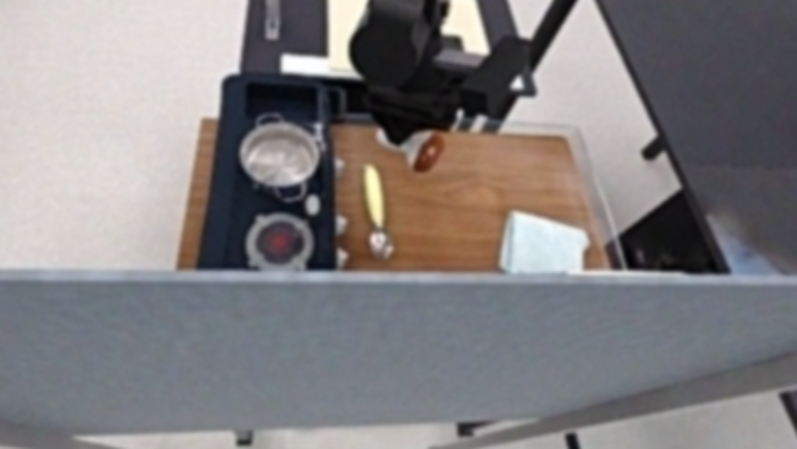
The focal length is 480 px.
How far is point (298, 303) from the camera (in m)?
0.193
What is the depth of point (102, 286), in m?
0.167
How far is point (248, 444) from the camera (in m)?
1.064
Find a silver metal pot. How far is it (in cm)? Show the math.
Position in the image: (263, 150)
Opposite edges: (243, 142), (311, 172)
Span in the image = √((311 − 243)² + (172 − 142)²) = 74 px
Real span ≈ 9.6 cm
Distance = focal length × real span / span in the image = 480 × 9.6 / 74 = 62.3 cm
